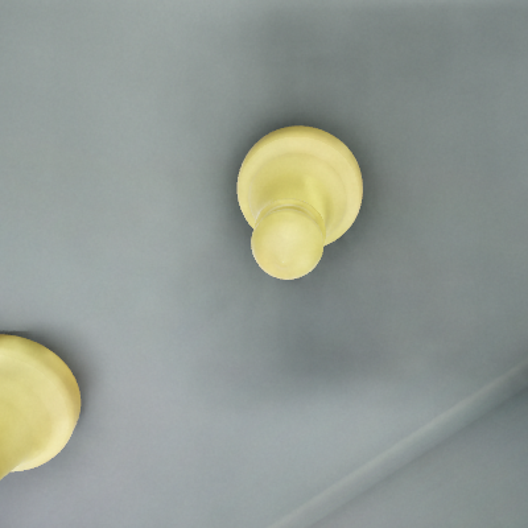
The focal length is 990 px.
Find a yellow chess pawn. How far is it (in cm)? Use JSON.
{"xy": [275, 196], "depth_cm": 15.6}
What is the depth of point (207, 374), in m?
0.189
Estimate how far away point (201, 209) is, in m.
0.175
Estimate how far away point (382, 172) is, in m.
0.173
